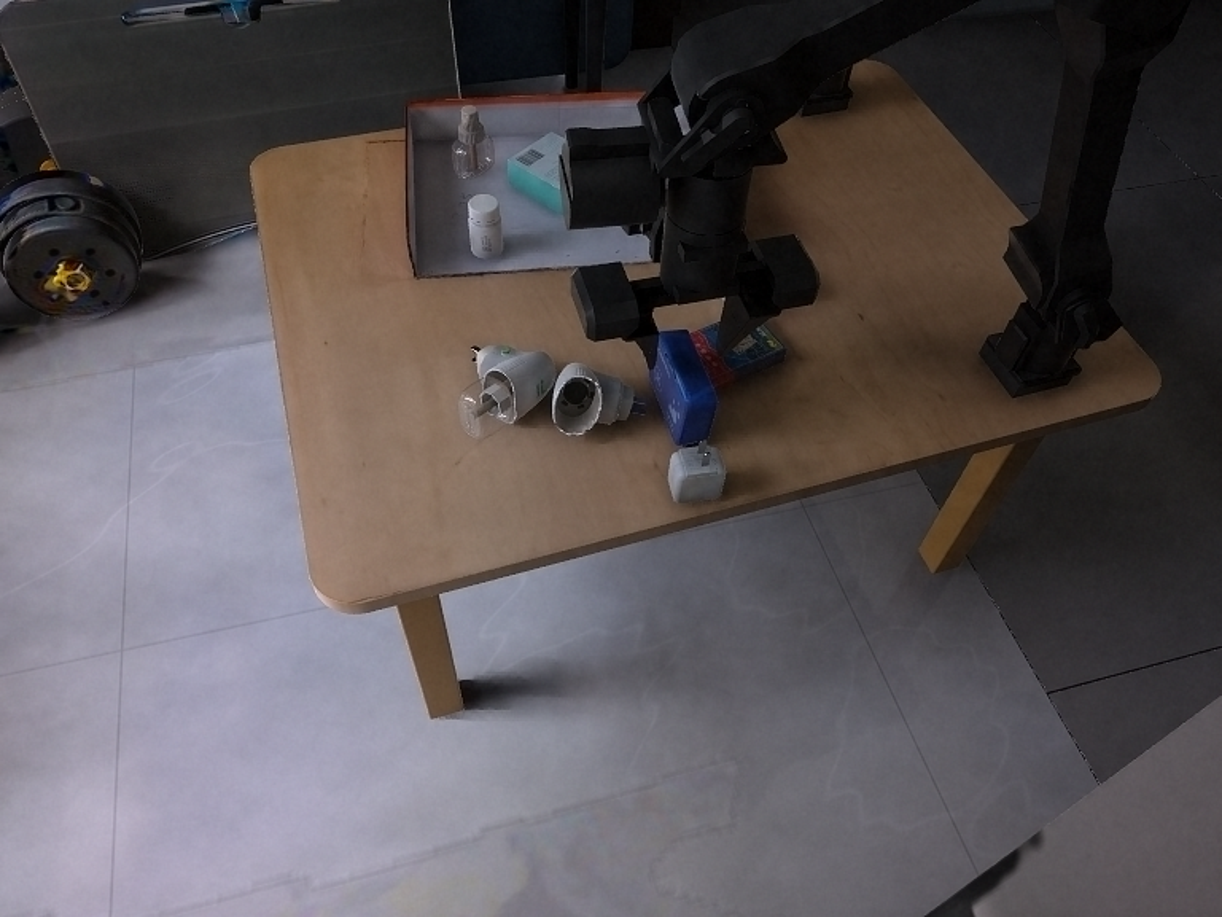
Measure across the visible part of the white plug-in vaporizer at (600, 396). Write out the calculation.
Real span ≈ 5.2 cm
Edge pixels: (587, 431), (609, 375)
Span in the image = √((609 − 587)² + (431 − 375)²) = 60 px
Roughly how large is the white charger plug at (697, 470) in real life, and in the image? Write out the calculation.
Real span ≈ 4.8 cm
Edge pixels: (668, 475), (725, 467)
Span in the image = √((725 − 668)² + (475 − 467)²) = 58 px
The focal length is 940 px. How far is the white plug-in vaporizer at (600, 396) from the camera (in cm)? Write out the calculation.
Depth = focal length × real span ÷ span in the image = 940 × 5.2 ÷ 60 = 81.5 cm
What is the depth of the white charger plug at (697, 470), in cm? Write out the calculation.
Depth = focal length × real span ÷ span in the image = 940 × 4.8 ÷ 58 = 77.8 cm
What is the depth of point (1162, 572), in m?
1.219
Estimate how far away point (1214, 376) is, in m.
1.440
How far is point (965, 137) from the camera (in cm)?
180.3
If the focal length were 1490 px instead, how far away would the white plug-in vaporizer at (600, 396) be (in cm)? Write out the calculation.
Depth = focal length × real span ÷ span in the image = 1490 × 5.2 ÷ 60 = 129.1 cm
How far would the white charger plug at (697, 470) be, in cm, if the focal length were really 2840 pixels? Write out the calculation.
Depth = focal length × real span ÷ span in the image = 2840 × 4.8 ÷ 58 = 235.0 cm
